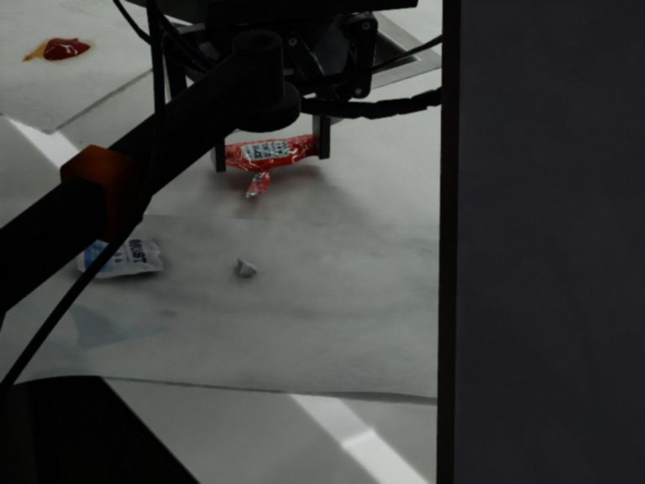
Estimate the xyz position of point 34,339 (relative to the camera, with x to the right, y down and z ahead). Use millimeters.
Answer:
(-120, 41, 965)

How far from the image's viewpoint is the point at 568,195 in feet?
2.665

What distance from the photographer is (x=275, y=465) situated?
4.239ft

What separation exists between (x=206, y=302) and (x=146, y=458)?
11.1 centimetres

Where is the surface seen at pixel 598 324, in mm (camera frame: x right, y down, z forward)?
(98, 29, 821)

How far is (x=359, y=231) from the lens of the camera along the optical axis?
1489mm

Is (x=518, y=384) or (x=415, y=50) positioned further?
(x=415, y=50)

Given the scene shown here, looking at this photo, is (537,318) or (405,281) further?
(405,281)

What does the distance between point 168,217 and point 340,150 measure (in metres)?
0.141

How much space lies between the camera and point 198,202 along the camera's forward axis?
1525 mm

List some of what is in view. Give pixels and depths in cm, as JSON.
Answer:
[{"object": "red sachet", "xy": [265, 158], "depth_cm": 153.7}]

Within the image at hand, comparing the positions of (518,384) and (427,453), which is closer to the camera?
(518,384)

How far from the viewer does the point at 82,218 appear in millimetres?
944

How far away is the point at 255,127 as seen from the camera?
1.046 m

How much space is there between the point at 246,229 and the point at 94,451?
17.4cm

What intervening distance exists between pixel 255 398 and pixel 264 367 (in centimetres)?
2.9

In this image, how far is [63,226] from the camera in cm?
93.3

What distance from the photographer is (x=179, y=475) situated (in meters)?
1.343
